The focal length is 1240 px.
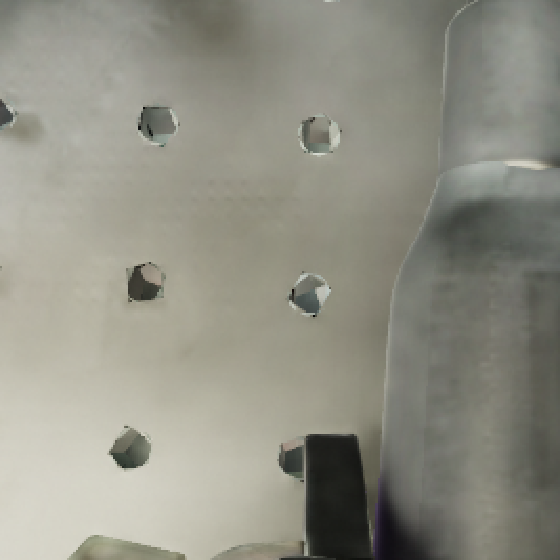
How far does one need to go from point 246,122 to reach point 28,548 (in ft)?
0.240

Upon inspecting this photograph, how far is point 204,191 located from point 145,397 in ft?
0.109

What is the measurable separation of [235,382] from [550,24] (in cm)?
7.1

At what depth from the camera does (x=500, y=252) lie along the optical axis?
14.9cm

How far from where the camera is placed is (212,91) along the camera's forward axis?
0.198 metres

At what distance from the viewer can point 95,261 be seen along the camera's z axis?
193 millimetres

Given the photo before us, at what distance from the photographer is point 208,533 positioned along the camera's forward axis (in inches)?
7.33

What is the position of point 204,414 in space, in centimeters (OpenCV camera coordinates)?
(-1.1, 2.1, 18.9)

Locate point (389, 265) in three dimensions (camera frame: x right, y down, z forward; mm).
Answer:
(17, -2, 193)

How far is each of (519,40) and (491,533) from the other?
64 mm

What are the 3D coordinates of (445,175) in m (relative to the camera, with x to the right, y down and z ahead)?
(0.022, -0.014, 0.161)

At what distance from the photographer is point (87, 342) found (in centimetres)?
19.1

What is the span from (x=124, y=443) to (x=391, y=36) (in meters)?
0.077

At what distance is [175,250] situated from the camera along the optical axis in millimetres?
193

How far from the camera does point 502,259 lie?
149mm

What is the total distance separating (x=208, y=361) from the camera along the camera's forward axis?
0.191 m

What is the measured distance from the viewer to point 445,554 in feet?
0.468
